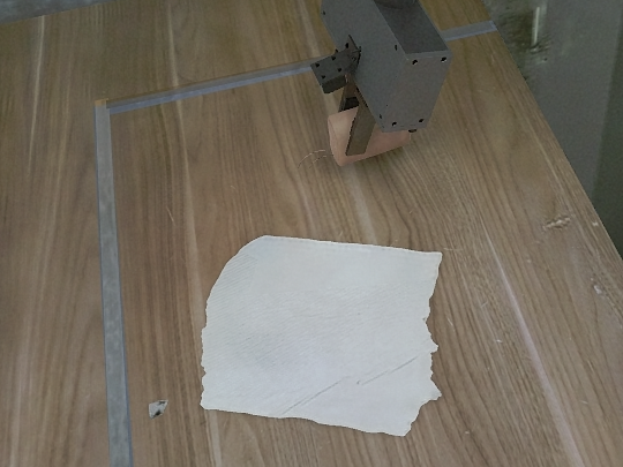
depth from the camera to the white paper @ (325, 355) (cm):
75.6
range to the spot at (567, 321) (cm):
75.0
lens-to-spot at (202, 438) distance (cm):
72.1
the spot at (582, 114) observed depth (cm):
148.2
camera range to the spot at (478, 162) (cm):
89.0
